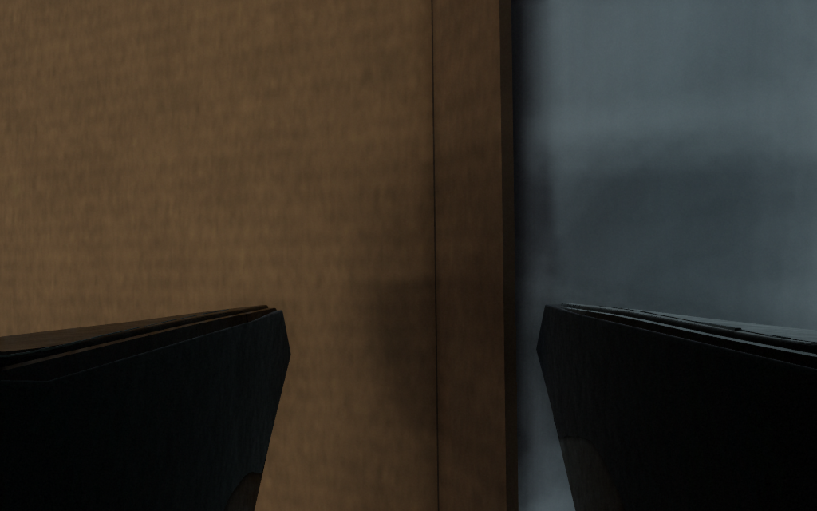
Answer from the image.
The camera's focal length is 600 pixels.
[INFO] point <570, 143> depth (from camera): 4.7in
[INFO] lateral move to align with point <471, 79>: 0.5in to the right
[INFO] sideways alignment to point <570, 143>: 1.2in to the right
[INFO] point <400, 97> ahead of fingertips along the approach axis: 2.0in
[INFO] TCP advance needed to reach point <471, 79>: 1.5in
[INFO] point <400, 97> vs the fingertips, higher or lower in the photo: higher
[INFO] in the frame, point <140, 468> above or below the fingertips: below
